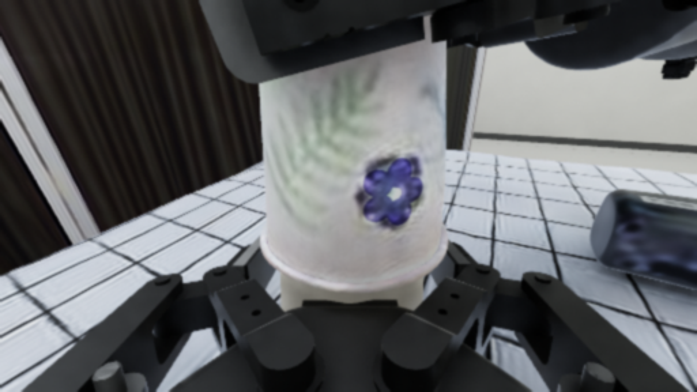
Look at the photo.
Find the distance between the dark bottle located at x=650, y=237 and the surface at x=331, y=227.
1. 10.0 cm 2. 35.2 cm 3. 66.3 cm 4. 18.7 cm
4. 18.7 cm
Find the distance between the surface at x=331, y=340 and the surface at x=557, y=306.
1. 3.1 cm 2. 6.8 cm
2. 6.8 cm
Find the distance between the surface at x=380, y=325 and the surface at x=611, y=199.
1. 41.9 cm 2. 27.8 cm 3. 18.5 cm 4. 12.2 cm
3. 18.5 cm
Find the distance between the surface at x=684, y=233 and the surface at x=120, y=374.
1. 43.5 cm 2. 24.3 cm
2. 24.3 cm
What's the extra depth of the dark bottle located at x=650, y=237 beyond the surface at x=331, y=227?
1. 10.7 cm 2. 3.5 cm 3. 7.4 cm 4. 5.1 cm
3. 7.4 cm
please estimate depth for the surface at x=120, y=374
1. 6.1 cm 2. 12.3 cm
1. 6.1 cm
How far is the surface at x=611, y=199 from me, looking through this camera?
1. 16.4 cm 2. 63.4 cm 3. 32.3 cm 4. 124.6 cm
1. 16.4 cm
Need the closer of the surface at x=684, y=233 and the surface at x=331, y=340 to the camera.
1. the surface at x=331, y=340 2. the surface at x=684, y=233
1. the surface at x=331, y=340
